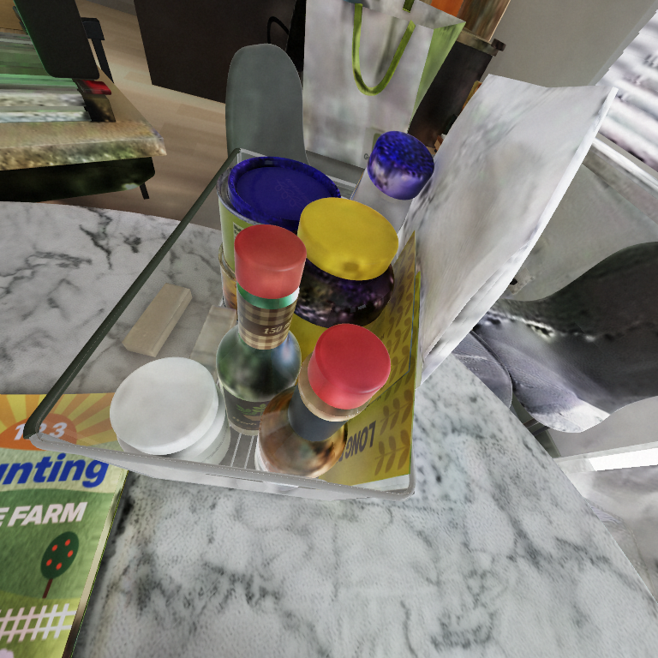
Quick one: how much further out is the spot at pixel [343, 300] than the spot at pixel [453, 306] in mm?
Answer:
by 51 millimeters
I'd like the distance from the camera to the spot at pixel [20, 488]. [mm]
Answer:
166 millimeters or so.
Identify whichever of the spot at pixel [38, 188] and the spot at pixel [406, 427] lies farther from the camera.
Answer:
The spot at pixel [38, 188] is farther.
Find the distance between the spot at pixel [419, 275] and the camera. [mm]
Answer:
That's 147 millimeters.
